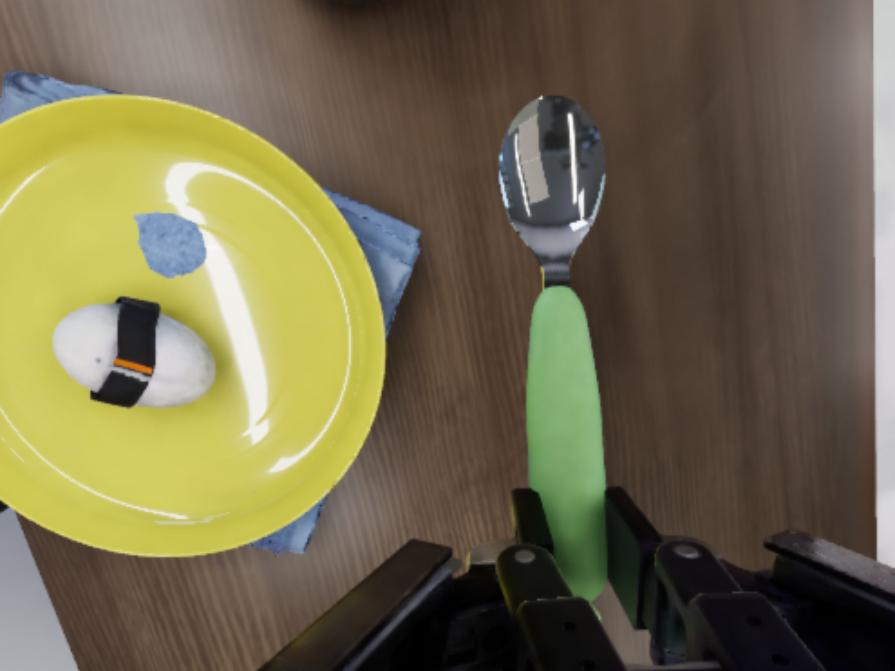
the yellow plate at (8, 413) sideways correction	Left by 222 millimetres.
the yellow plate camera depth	254 millimetres.
